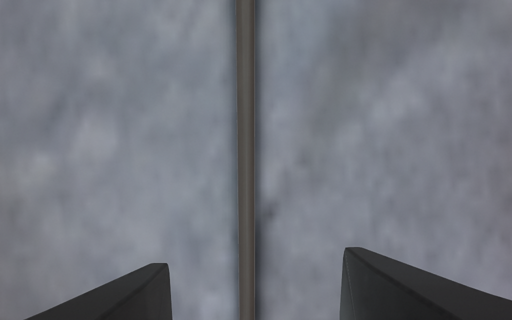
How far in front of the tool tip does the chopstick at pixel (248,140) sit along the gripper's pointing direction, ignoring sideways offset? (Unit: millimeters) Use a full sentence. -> Moving straight along its axis, the tool tip reaches the level of the chopstick at pixel (248,140) after 68 mm.
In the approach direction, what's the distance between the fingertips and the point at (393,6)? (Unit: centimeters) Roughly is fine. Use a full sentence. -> Only counting the approach direction, the point at (393,6) is forward of the fingertip plane by 9 cm.
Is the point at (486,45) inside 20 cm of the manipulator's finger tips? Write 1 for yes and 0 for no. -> 1
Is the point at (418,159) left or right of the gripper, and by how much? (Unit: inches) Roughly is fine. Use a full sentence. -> The arm's lateral step to align the jaws with the point at (418,159) is 2 in right.
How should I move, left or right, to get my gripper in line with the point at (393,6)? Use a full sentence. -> Relative to the end effector, the point at (393,6) falls on the right.
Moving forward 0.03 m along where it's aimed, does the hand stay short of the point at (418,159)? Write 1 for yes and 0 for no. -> 1
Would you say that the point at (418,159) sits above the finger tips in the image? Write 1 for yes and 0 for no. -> 1.
